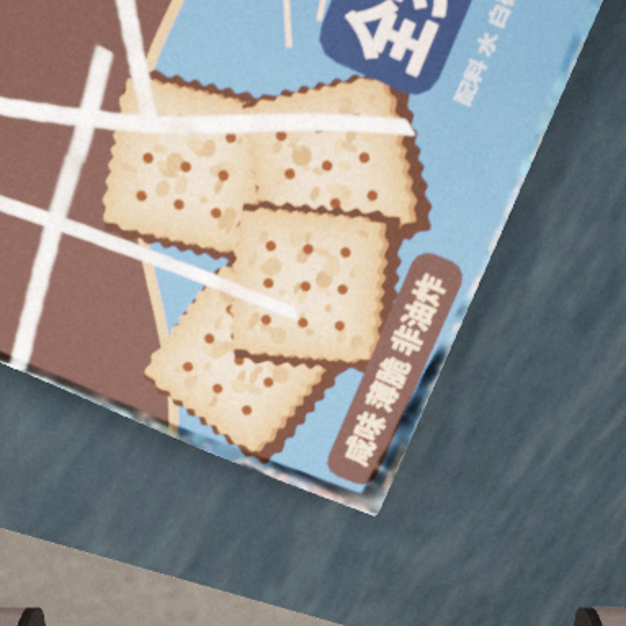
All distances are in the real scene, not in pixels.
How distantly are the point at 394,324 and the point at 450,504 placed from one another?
0.293ft

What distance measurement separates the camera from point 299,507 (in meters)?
0.270

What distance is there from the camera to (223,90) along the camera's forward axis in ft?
0.638

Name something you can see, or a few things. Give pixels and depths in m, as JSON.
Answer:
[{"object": "blue snack box", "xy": [218, 143], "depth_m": 0.197}]

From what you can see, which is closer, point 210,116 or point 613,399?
point 210,116

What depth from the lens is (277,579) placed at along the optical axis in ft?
0.904

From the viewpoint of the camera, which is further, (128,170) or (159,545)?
(159,545)

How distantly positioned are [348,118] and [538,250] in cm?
8.7

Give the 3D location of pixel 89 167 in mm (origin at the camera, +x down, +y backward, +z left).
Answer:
(-34, -198, 52)

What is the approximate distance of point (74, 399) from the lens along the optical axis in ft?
0.858

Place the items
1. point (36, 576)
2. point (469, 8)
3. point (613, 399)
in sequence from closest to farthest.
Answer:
point (469, 8) < point (613, 399) < point (36, 576)

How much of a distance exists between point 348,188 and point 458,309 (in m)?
0.040

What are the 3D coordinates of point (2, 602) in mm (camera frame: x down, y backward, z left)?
(359, -1064, 386)

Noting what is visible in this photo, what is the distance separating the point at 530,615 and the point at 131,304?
0.170 m

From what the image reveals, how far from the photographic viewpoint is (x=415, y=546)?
27.4cm

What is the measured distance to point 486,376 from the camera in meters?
0.262

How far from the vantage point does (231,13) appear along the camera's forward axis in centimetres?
19.1

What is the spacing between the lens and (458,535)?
0.273 m
